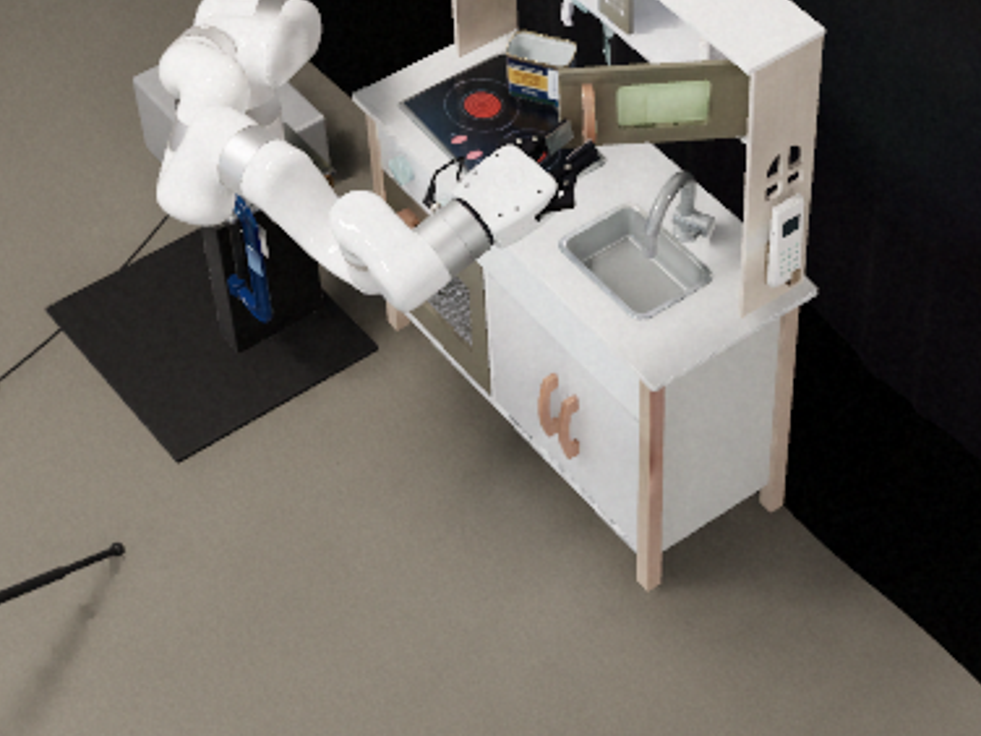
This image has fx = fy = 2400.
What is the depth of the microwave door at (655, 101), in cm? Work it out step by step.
Physical size ≈ 23.3 cm
Edge pixels: (558, 108), (748, 96)
Size in the image = √((748 − 558)² + (108 − 96)²) = 190 px
Distance = focal length × physical size / size in the image = 2400 × 23.3 / 190 = 294.3 cm
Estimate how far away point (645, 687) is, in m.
3.398
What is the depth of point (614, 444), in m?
3.365
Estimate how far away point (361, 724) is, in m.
3.342
